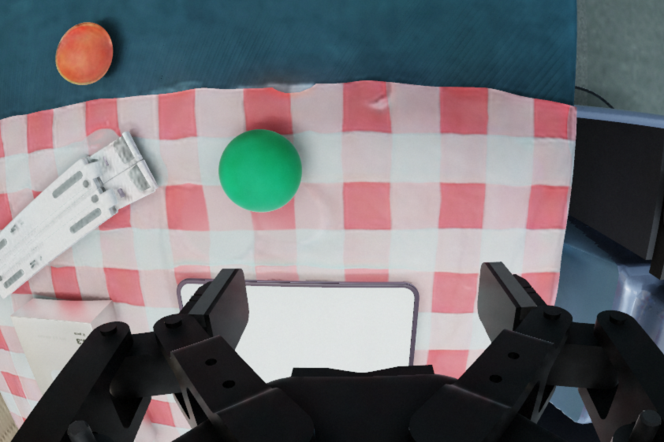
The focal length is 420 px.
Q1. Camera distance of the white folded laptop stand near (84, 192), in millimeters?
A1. 327

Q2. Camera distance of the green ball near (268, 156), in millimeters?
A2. 282

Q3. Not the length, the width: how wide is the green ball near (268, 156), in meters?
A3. 0.062

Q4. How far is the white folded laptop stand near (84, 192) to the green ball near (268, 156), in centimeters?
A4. 19.5

